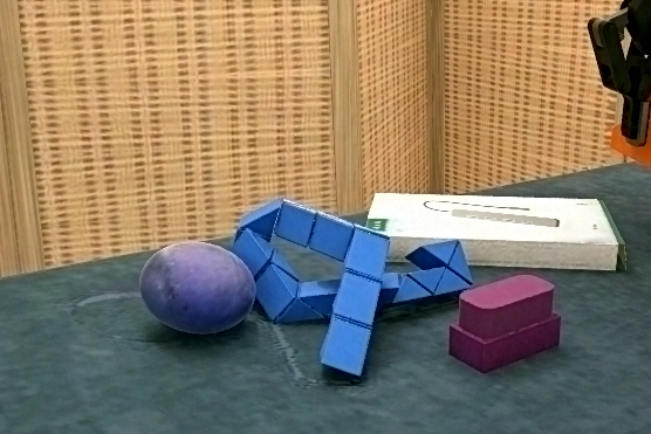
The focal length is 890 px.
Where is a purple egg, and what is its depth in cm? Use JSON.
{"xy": [223, 286], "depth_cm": 53.3}
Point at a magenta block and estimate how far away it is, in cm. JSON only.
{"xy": [520, 314], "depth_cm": 51.7}
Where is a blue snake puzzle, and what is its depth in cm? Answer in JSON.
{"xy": [265, 264], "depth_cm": 59.4}
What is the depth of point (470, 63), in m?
1.751
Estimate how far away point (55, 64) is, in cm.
121.3
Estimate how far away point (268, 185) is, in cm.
135.7
